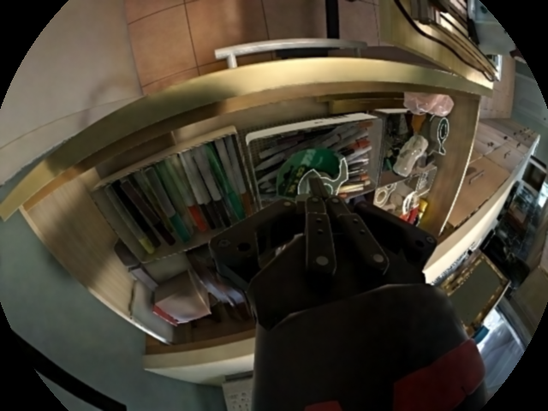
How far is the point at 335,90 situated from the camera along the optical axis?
148 millimetres

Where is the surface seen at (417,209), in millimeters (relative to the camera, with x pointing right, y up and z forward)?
(390, -10, 448)

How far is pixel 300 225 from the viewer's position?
0.124m

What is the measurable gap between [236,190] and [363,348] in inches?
10.85

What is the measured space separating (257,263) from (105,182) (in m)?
0.246

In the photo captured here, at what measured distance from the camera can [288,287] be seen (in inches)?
2.79

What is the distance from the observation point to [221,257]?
8.5 cm

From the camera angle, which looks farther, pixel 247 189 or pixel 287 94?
pixel 247 189

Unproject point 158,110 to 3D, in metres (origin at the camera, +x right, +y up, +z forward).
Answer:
(-0.074, 0.060, 0.103)

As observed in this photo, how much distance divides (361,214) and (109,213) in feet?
1.054

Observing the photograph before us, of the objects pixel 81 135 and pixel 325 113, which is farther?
pixel 325 113

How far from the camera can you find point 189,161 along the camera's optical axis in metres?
0.239

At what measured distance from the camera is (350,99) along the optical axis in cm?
27.7

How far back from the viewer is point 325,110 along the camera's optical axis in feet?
0.959

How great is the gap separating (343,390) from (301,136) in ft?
0.928

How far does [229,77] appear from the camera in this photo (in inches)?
4.17

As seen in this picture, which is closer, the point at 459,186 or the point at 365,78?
the point at 365,78
